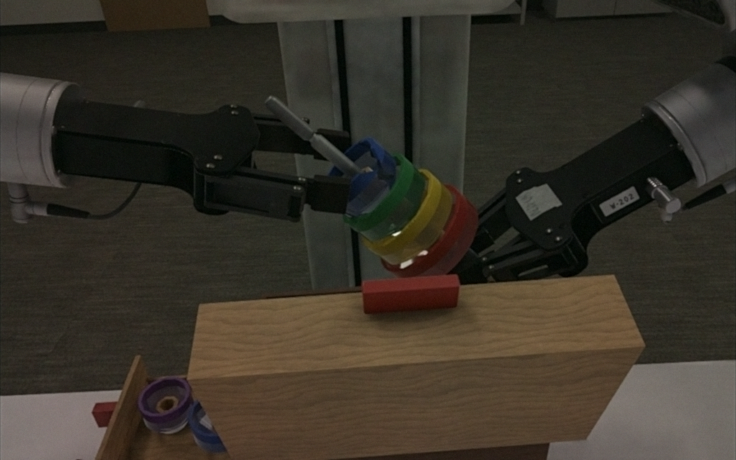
Operator: Quick check: how far is the purple rimmed glass at (163,416) from the point at (356,403)?
A) 1241 mm
B) 685 mm
C) 208 mm
D) 378 mm
Robot: C) 208 mm
Operator: Determine whether the purple rimmed glass at (163,416) is positioned at a distance of less than 200 mm from the camera.
A) Yes
B) No
Robot: B) No
Operator: From where the camera is, is the point at (520,423) the more distant one compared to the point at (379,303)?
A) Yes
B) No
Robot: A) Yes
Operator: what depth is the point at (300,441) at
A) 303 mm
B) 518 mm
Robot: A) 303 mm
Operator: Straight-line distance, the point at (251,246) to the point at (392,7)?
A) 1703 mm
B) 371 mm
C) 1025 mm
D) 617 mm
Robot: A) 1703 mm
Operator: camera to the point at (392,7) distance pls
A) 1403 mm
B) 804 mm
C) 461 mm
Robot: C) 461 mm
Operator: the point at (356,403) vs the point at (251,246), which is further away
A) the point at (251,246)
B) the point at (356,403)
Robot: A) the point at (251,246)
